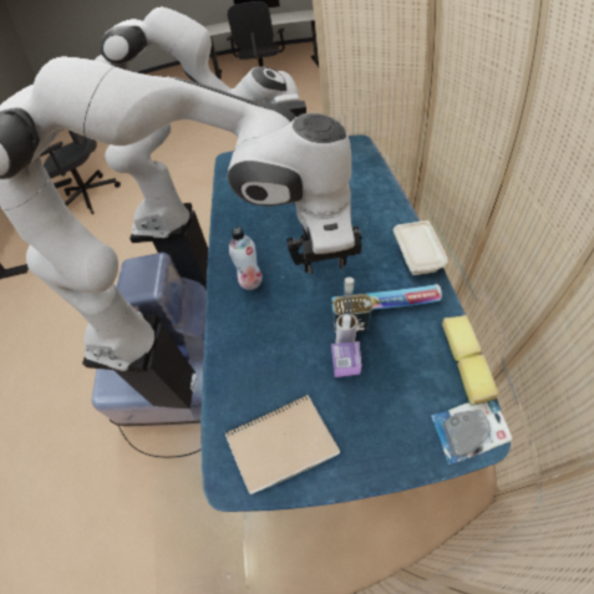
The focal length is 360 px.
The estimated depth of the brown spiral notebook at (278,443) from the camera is 0.747 m.
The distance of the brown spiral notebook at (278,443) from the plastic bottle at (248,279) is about 0.444 m.
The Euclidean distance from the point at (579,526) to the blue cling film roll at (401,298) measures 0.712 m.
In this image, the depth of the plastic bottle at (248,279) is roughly 0.973 m.
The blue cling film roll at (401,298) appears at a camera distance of 0.917 m.
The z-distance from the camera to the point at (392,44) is 1.141 m.
